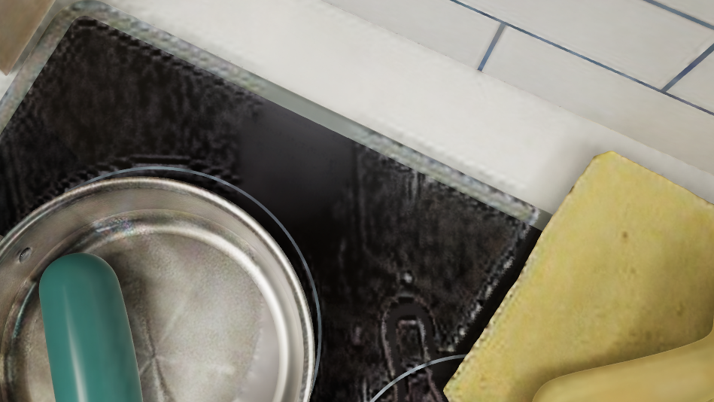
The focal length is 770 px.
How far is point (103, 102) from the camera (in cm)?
25.8
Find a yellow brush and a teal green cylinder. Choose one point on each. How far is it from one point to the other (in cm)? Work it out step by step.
Yellow brush: at (692, 382), depth ~ 21.7 cm
Teal green cylinder: at (75, 356), depth ~ 21.1 cm
Difference in the image plane ~ 17.2 cm
Depth difference = 21.7 - 21.1 = 0.6 cm
Straight-line distance = sqrt(difference in the image plane**2 + depth difference**2) = sqrt(17.2**2 + 0.6**2) = 17.2 cm
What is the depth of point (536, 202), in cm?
25.2
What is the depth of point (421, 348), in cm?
23.7
